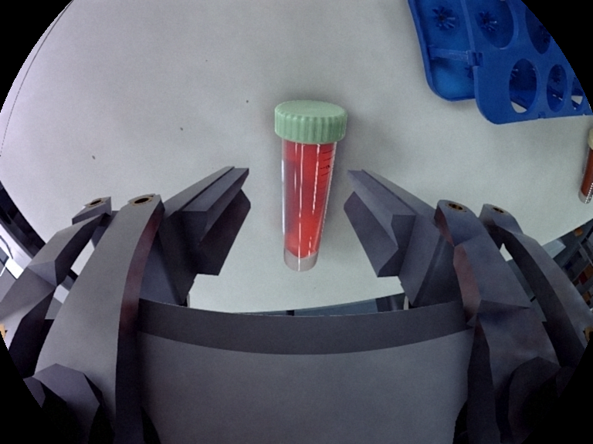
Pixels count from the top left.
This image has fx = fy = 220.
**Question:** Work out how the tool tip must move in its own frame to touch the red test tube @ (303, 238).
**Answer:** right by 0.4 cm; down by 3.7 cm; forward by 1.3 cm

**Question:** sideways offset the spot at (306, 48) vs gripper
**Answer:** right by 0.5 cm

**Question:** need the TCP aimed at the spot at (337, 148), camera frame up or down?
**Answer:** up

